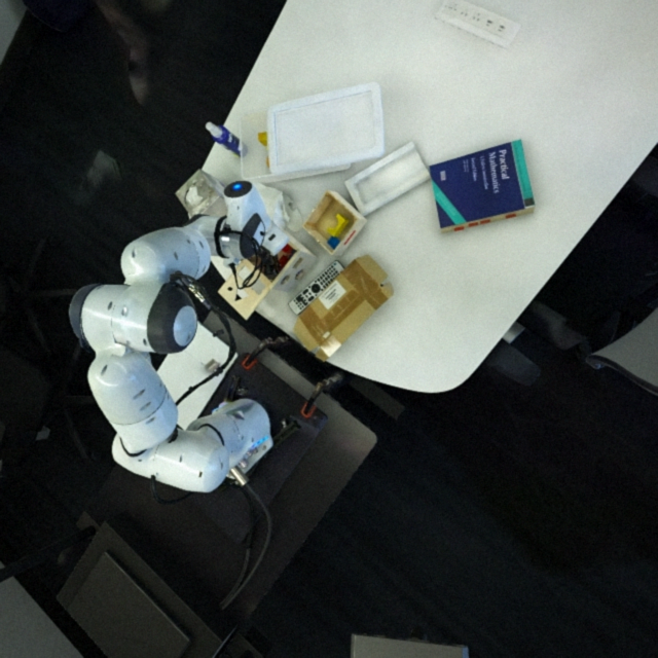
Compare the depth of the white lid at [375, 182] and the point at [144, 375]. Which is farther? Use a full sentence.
Seen from the camera, of the white lid at [375, 182] and the point at [144, 375] the further one is the white lid at [375, 182].
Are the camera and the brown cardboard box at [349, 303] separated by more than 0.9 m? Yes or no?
Yes.
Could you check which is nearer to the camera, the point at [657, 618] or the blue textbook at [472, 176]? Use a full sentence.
In the comparison between the point at [657, 618] and the blue textbook at [472, 176], the closer to the camera is the blue textbook at [472, 176].
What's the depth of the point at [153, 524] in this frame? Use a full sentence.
The range from the camera to the point at [153, 524] is 1.44 m.
